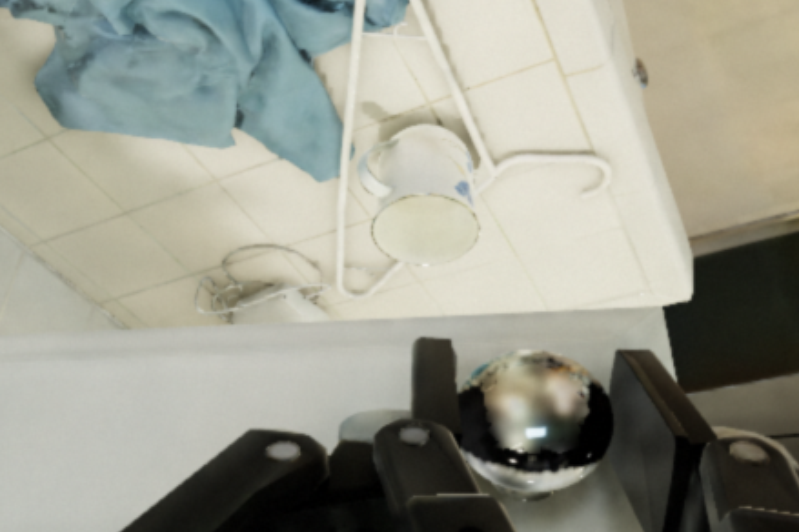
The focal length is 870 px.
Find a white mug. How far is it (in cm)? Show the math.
Position in the image: (417, 184)
Edge pixels: (406, 127), (436, 264)
Size in the image = sqrt((436 - 406)**2 + (264 - 127)**2) = 140 px
Physical size ~ 11.9 cm
Distance = focal length * physical size / size in the image = 870 * 11.9 / 140 = 74.0 cm
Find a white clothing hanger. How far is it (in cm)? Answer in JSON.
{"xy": [486, 170], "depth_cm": 79.2}
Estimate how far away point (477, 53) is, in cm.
70.1
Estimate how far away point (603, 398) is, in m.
0.16
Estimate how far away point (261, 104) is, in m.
0.71
